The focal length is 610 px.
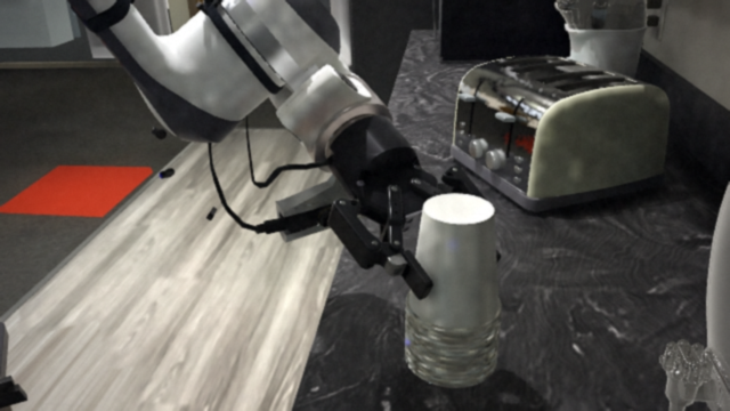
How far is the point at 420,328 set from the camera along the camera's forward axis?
0.50m

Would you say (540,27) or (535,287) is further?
(540,27)

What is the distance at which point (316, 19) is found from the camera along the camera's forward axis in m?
0.53

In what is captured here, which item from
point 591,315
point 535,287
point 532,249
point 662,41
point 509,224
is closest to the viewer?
point 591,315

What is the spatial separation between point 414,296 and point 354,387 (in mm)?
150

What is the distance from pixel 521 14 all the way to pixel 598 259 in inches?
46.70

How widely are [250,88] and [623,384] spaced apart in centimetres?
45.0

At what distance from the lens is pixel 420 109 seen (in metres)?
1.43

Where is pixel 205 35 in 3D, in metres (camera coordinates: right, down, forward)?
(-0.135, -0.144, 0.515)

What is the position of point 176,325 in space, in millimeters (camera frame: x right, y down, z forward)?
(-645, 411, 2069)

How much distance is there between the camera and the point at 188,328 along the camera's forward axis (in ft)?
6.74

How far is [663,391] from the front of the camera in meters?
0.58

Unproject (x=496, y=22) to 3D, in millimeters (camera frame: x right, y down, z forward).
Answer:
(392, -544, 1801)

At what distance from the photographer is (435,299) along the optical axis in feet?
1.58

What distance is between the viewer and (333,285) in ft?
2.50

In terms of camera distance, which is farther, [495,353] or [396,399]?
[396,399]

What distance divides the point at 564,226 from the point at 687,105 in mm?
463

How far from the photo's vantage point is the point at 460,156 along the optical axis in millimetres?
1090

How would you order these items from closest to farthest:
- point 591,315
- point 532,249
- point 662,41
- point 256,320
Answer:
1. point 591,315
2. point 532,249
3. point 662,41
4. point 256,320

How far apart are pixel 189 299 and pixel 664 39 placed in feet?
5.64

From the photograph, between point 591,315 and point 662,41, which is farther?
point 662,41

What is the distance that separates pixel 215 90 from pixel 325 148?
11.4cm

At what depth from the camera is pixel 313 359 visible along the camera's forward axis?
2.090 ft
